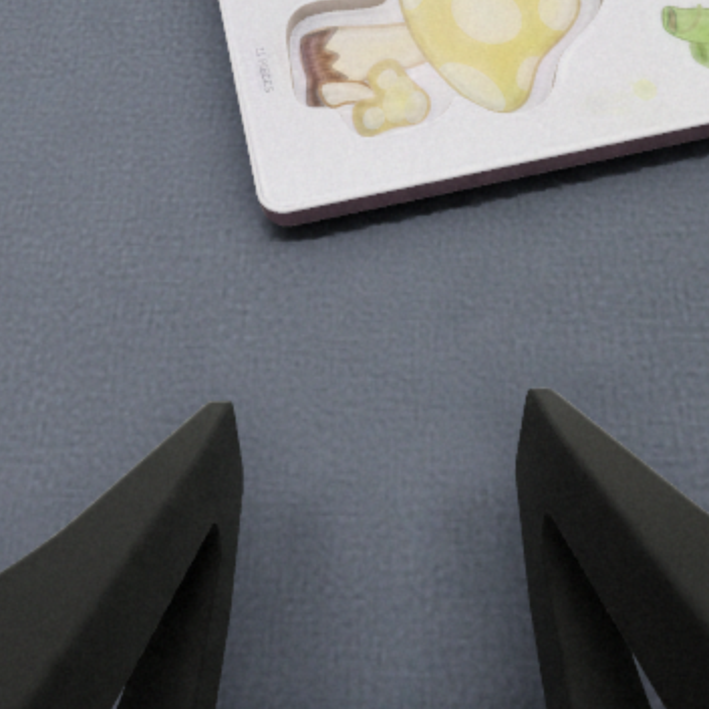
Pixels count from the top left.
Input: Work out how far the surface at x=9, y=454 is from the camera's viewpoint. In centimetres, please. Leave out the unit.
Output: 13.3
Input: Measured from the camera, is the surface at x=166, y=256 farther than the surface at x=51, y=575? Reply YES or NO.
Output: YES
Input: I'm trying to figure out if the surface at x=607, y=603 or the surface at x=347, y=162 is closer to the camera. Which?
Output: surface at x=607, y=603
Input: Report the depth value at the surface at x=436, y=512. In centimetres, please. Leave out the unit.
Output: 12.5
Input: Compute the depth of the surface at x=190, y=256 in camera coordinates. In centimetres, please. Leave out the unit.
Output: 14.3
